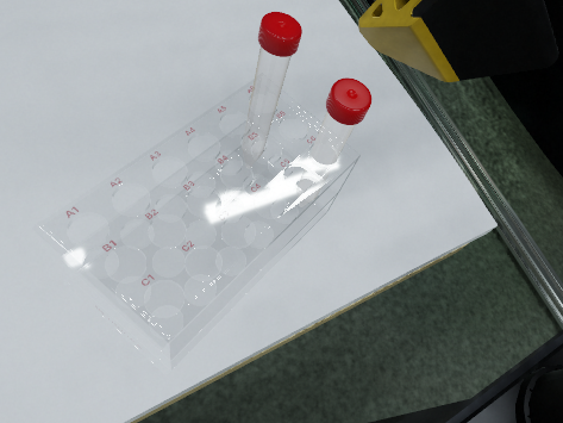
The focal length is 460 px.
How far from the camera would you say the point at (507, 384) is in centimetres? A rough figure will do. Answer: The camera is 29 cm from the point at (507, 384).
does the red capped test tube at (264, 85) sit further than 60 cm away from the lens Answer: nope
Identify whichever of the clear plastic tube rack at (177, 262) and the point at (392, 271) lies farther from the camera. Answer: The point at (392, 271) is more distant.
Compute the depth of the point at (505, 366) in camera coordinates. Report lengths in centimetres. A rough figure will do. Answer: Looks like 95 cm.
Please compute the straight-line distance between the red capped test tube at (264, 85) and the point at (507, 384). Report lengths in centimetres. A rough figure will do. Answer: Straight line: 25 cm.
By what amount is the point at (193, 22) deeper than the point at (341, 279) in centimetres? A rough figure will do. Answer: By about 9 cm.
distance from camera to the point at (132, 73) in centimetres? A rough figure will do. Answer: 36 cm, roughly.
